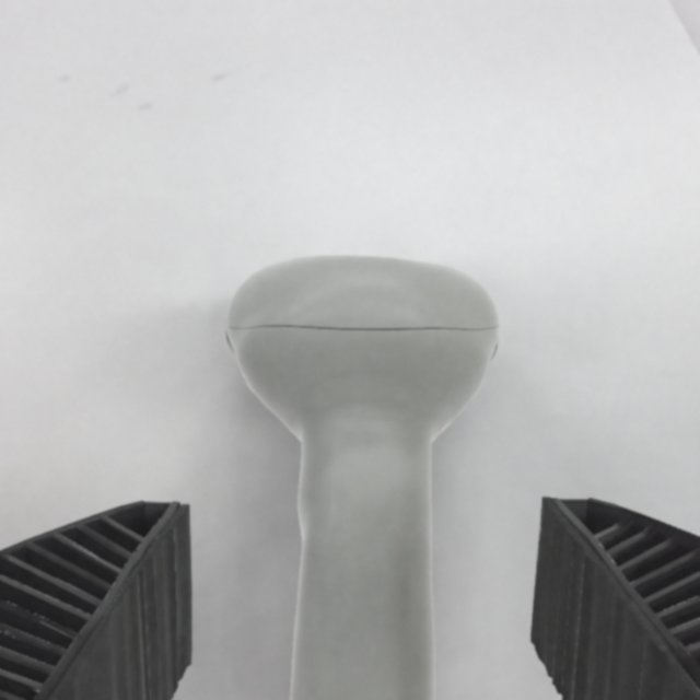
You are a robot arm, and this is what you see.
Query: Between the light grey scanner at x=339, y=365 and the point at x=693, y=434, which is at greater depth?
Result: The point at x=693, y=434 is the farther one.
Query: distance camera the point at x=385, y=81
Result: The point at x=385, y=81 sits about 12.1 inches away.
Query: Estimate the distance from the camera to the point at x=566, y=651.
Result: Around 4.5 inches.
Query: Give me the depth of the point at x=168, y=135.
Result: It's roughly 11.6 inches from the lens.
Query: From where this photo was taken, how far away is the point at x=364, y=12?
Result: Approximately 12.8 inches.
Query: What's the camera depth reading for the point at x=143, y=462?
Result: Depth: 9.3 inches.
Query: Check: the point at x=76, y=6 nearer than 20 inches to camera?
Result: Yes
